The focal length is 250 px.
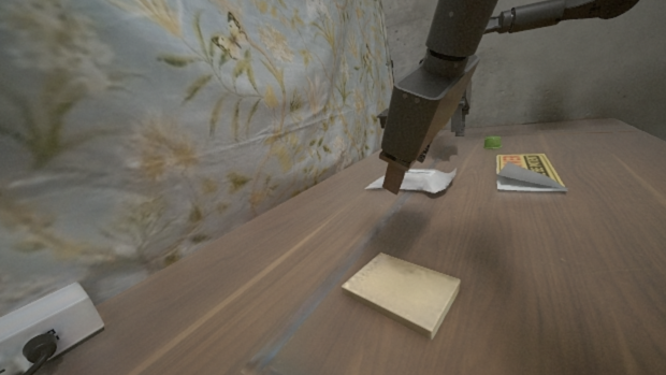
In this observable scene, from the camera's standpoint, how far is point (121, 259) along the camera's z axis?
344mm

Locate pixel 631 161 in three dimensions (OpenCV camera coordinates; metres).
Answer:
(0.603, -0.052, 0.508)

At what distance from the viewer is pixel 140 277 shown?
37.3 cm

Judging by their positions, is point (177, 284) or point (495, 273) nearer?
point (495, 273)

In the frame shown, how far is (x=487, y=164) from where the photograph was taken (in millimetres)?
630

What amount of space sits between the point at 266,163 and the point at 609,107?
122.0 centimetres

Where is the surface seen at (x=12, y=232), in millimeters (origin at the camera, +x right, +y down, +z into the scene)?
(-334, 47, 261)

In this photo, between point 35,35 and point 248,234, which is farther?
point 248,234

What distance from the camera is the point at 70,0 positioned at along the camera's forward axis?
23.8 cm

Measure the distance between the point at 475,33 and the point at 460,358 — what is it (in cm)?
26.9

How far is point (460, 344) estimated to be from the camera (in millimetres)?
206

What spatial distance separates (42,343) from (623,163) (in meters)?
0.918

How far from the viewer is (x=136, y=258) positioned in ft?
1.181

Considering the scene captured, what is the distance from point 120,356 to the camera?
24.8 cm

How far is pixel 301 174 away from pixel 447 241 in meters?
0.385

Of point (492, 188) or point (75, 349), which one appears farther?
point (492, 188)

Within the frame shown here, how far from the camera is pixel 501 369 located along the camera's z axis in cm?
18.4
